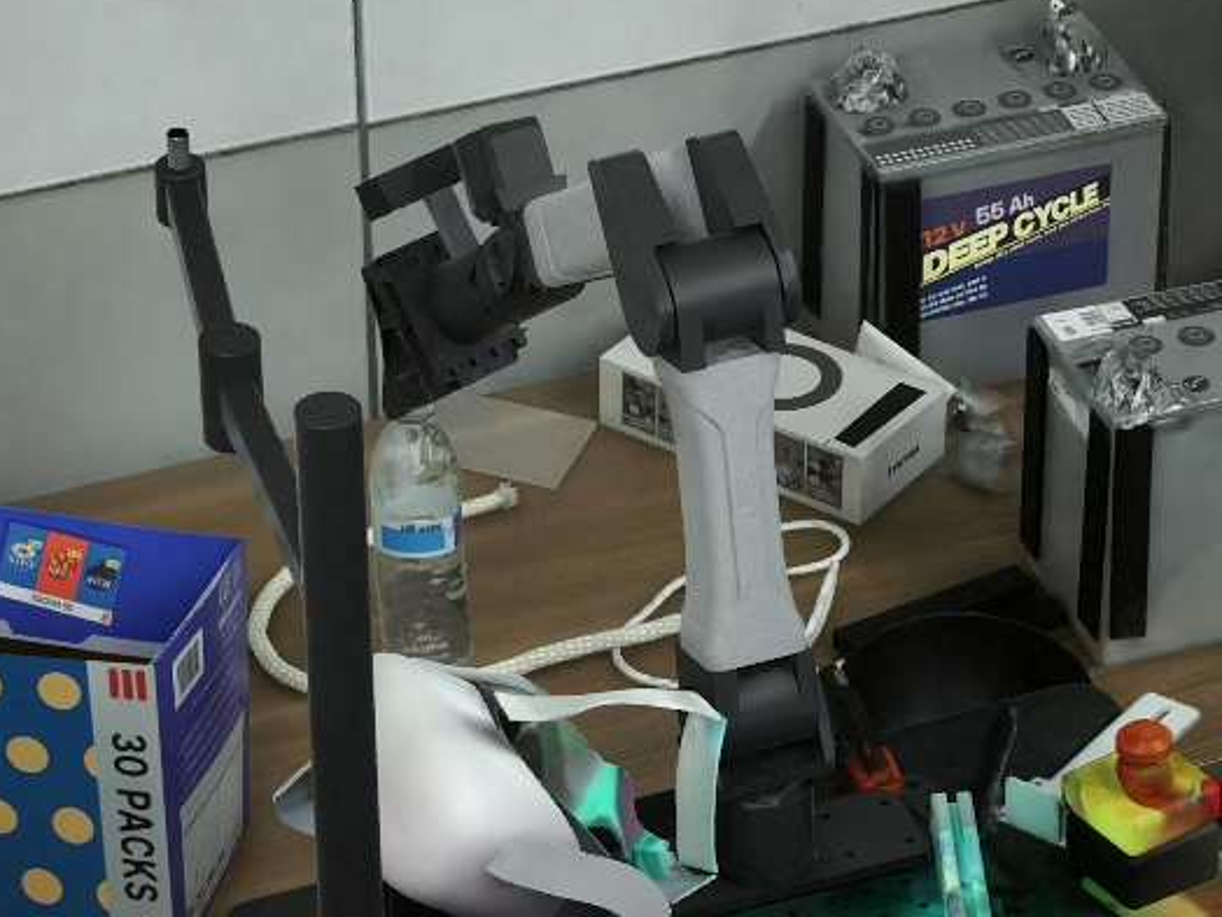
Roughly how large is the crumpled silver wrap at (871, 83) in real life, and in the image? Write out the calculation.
Physical span ≈ 5.0 cm
Edges: (844, 111), (892, 63)
Apparent span = √((892 - 844)² + (111 - 63)²) = 68 px
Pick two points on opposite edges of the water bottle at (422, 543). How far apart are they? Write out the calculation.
Physical span ≈ 5.9 cm
Edges: (373, 547), (461, 541)
Apparent span = √((461 - 373)² + (547 - 541)²) = 88 px
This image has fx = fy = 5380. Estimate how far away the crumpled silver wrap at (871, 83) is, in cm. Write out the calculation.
Distance from the camera = focal length × physical span / apparent span = 5380 × 5.0 / 68 = 395.6 cm
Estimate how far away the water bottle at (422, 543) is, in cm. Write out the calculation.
Distance from the camera = focal length × physical span / apparent span = 5380 × 5.9 / 88 = 360.7 cm
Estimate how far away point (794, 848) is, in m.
3.26
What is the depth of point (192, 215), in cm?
282.9
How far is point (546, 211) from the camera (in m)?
3.33
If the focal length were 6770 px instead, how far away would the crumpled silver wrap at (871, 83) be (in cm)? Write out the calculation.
Distance from the camera = focal length × physical span / apparent span = 6770 × 5.0 / 68 = 497.8 cm
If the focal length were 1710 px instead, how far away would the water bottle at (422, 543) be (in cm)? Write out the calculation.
Distance from the camera = focal length × physical span / apparent span = 1710 × 5.9 / 88 = 114.6 cm
